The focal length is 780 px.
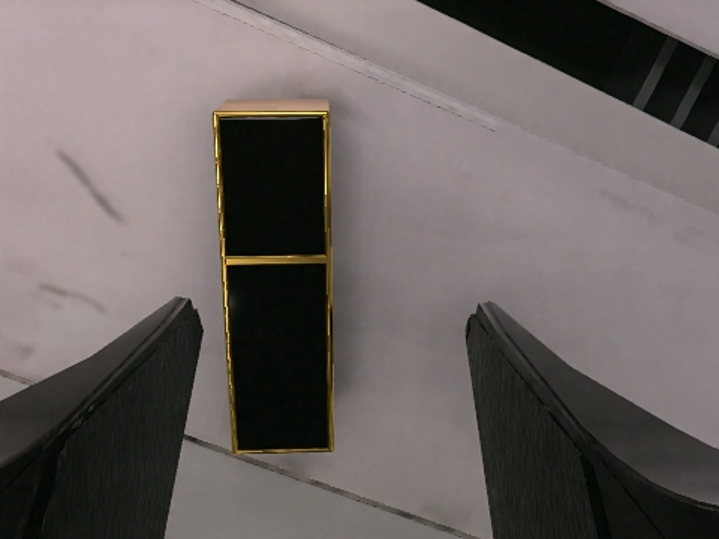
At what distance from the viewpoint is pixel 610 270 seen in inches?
7.27

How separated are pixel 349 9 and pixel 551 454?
0.112 meters

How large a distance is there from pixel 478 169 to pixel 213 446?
9.4 cm

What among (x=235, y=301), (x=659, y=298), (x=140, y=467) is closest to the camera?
(x=140, y=467)

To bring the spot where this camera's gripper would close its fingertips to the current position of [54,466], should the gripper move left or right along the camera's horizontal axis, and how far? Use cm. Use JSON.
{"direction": "left", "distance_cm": 2.7}

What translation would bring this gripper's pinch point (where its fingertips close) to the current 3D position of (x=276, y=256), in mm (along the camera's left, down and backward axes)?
(11, -9, -14)

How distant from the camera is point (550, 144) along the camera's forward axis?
0.175 m

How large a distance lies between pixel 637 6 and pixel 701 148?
4.0cm

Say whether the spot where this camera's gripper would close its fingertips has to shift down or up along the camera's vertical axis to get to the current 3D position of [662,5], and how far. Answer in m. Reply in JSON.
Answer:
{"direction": "up", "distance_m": 0.062}

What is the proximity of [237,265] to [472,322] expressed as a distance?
0.158 feet

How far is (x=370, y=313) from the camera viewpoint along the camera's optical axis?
0.185 m

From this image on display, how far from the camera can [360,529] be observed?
205mm

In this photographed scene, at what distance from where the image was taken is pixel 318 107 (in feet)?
0.504

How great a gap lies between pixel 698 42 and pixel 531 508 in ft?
0.375

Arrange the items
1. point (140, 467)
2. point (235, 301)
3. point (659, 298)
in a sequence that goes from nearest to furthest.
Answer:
point (140, 467) < point (235, 301) < point (659, 298)

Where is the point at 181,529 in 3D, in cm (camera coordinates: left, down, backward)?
(4.6, 6.7, -20.2)

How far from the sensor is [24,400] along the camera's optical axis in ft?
0.306

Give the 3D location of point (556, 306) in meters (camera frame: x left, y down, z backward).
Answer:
(-0.047, 0.009, -0.187)

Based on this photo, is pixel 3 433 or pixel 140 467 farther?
pixel 140 467

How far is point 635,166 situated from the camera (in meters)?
0.185

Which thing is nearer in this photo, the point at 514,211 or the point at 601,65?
the point at 514,211

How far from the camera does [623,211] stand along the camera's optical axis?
18.0 cm

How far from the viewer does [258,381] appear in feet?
0.541

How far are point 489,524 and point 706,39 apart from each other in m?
0.129

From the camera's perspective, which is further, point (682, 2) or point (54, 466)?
point (682, 2)

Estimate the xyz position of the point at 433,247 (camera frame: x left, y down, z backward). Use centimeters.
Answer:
(-1.7, -0.5, -18.1)

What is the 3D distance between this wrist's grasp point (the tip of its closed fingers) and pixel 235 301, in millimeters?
26
